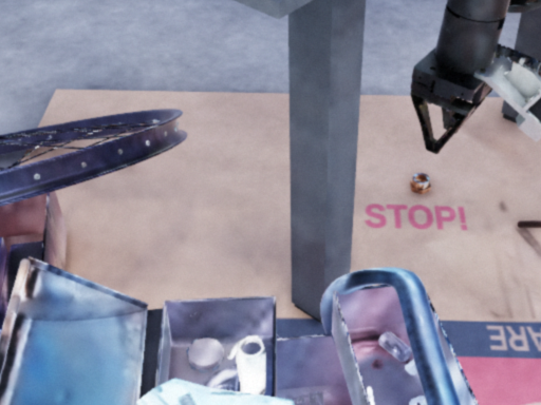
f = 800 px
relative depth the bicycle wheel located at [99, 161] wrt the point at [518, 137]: -402 mm
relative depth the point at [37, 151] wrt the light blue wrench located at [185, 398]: 474 mm
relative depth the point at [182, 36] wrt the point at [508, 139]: 236 mm
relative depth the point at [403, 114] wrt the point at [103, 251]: 190 mm
